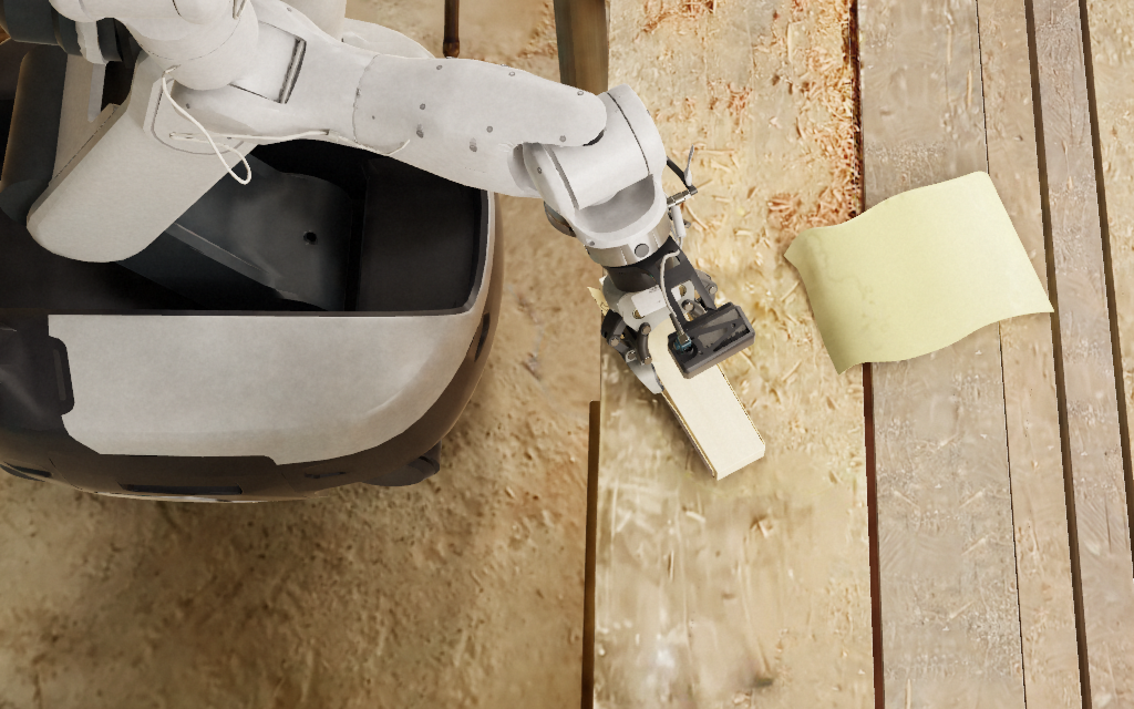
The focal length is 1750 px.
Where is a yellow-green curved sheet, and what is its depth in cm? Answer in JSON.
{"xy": [933, 236], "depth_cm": 159.7}
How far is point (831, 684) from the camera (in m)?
1.485
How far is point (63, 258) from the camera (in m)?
2.250
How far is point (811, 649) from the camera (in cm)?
149.7
